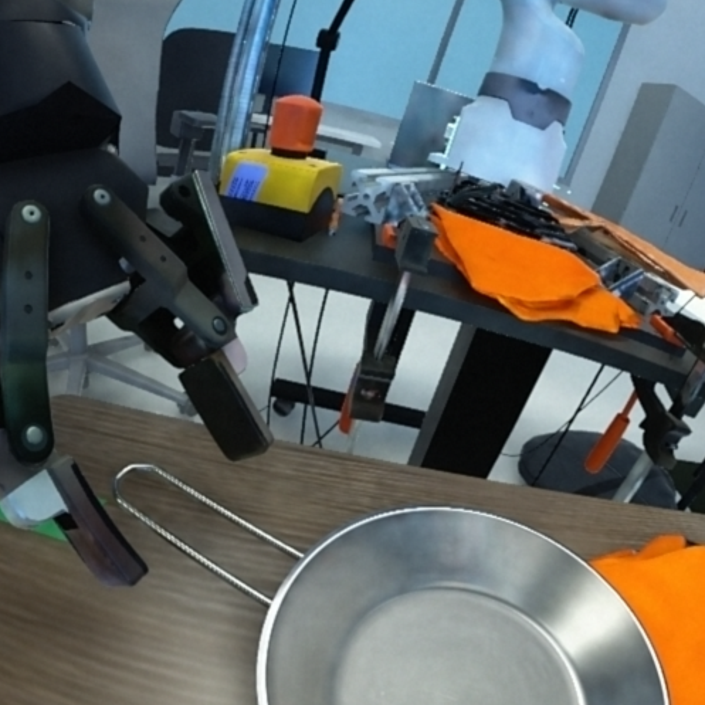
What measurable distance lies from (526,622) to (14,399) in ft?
0.594

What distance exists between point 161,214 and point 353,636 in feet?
0.528

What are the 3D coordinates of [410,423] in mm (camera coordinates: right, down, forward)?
(165, 201, 1325)

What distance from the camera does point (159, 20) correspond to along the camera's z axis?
1.098 metres

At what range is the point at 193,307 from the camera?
5.78 inches

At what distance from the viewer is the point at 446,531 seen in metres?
0.163

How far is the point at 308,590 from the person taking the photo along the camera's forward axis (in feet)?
0.419

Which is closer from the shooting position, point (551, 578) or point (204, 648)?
point (204, 648)

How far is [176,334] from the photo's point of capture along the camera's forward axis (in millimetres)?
162

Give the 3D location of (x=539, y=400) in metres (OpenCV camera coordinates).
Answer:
(0.758, 0.185, 1.807)

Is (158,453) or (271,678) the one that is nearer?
(271,678)

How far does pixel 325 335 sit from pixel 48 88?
5.843 feet

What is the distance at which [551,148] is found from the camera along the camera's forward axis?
0.521 m

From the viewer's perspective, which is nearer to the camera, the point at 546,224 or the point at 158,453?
the point at 158,453

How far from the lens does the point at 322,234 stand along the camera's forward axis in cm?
37.4

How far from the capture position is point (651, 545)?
179 millimetres

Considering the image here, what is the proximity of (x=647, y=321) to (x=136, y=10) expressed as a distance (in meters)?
1.519

